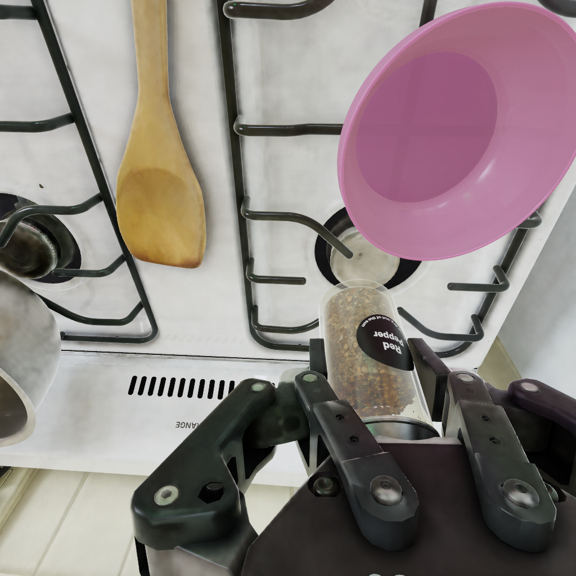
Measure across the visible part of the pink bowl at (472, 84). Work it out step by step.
Actual size ≈ 12.1 cm
Edge pixels: (456, 10), (456, 256)
Size in pixels = 256 - 10 = 246 px
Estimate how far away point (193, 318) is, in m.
0.34
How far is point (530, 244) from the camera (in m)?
0.27
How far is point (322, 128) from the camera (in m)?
0.21
